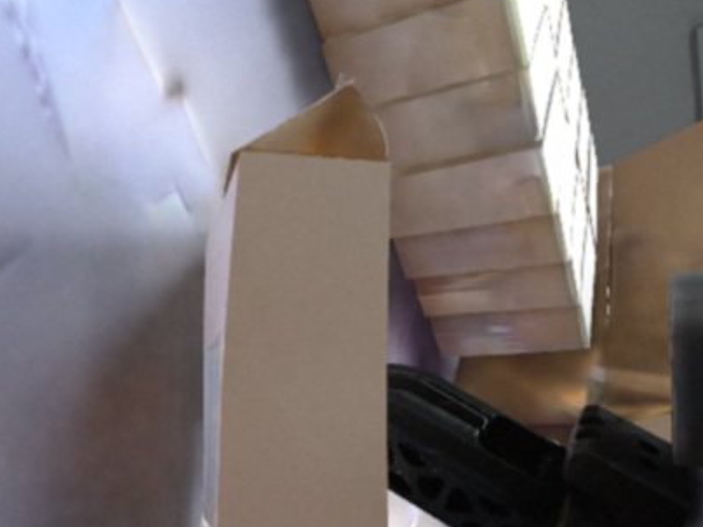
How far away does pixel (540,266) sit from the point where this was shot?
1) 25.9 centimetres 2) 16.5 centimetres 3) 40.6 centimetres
3
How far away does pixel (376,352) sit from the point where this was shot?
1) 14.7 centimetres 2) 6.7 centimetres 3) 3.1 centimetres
1
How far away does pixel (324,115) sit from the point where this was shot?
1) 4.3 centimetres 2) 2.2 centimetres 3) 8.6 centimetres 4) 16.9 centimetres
4
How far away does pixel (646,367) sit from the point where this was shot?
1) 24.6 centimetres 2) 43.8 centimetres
2
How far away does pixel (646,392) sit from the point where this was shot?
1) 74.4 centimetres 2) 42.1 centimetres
2
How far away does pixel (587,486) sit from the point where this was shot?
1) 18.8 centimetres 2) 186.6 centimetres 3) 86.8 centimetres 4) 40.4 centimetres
1
